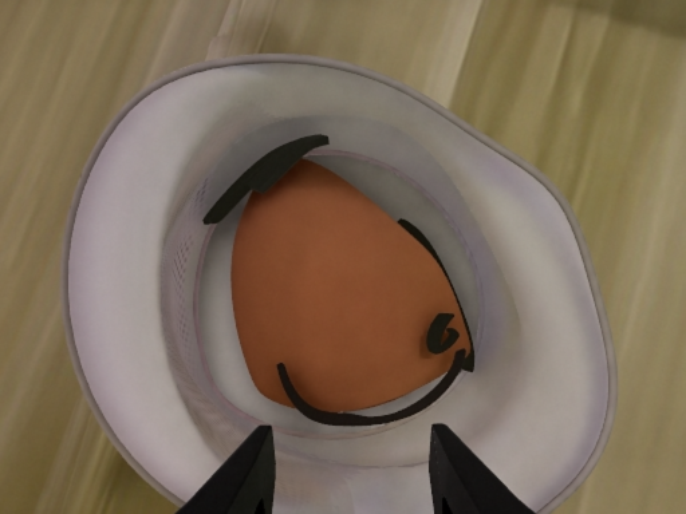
[request] Which has the larger depth value, the spot at [300, 313] or the spot at [480, 178]?
[reply] I think the spot at [300, 313].
[request] Which sits further from the lens, the spot at [232, 249] or the spot at [310, 494]?
[reply] My answer is the spot at [232, 249].
[request] How far does the spot at [310, 71] lie from the point of view of this shot? Roughly is fine.
[reply] Close to 6 inches.
